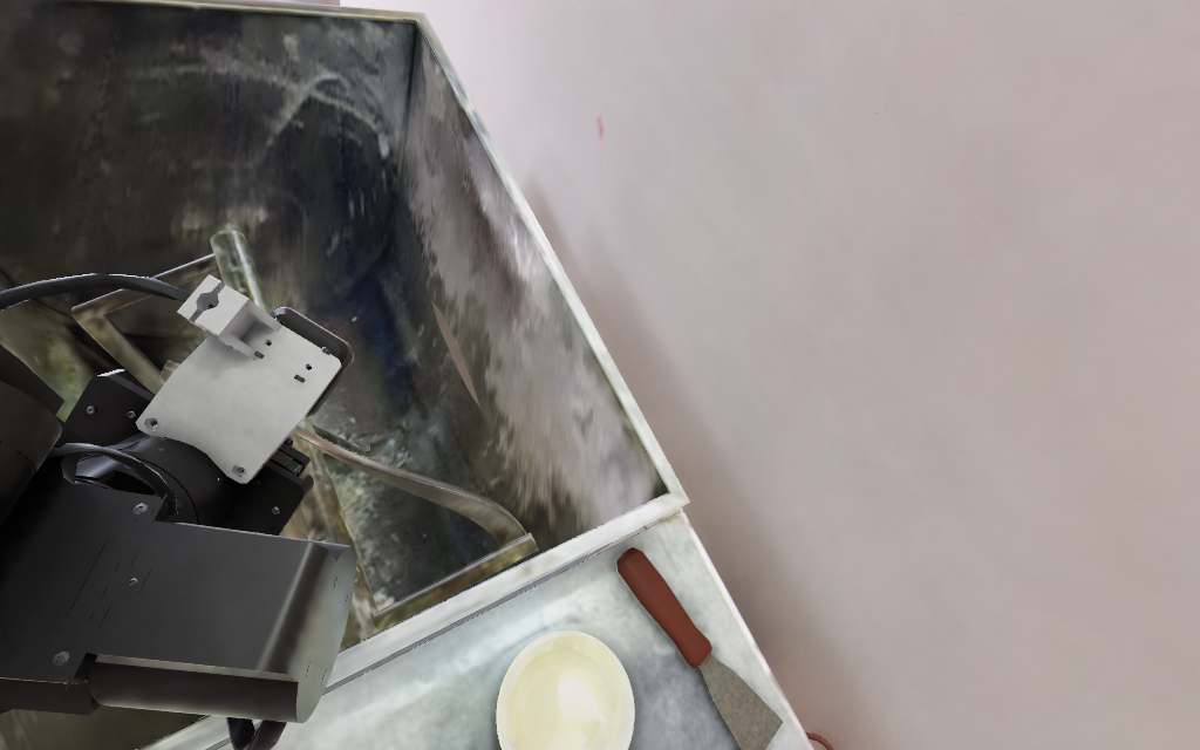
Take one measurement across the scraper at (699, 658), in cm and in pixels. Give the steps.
True size ≈ 15.2 cm
Endpoints: (617, 560), (769, 743)
Size in the image = √((769 - 617)² + (743 - 560)²) = 238 px
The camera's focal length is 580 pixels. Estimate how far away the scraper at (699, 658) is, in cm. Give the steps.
Depth = focal length × true size / size in the image = 580 × 15.2 / 238 = 37.0 cm
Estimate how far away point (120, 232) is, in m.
0.555
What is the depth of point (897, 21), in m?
0.301
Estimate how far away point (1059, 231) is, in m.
0.267
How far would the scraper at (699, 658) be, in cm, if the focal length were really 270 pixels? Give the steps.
Depth = focal length × true size / size in the image = 270 × 15.2 / 238 = 17.2 cm
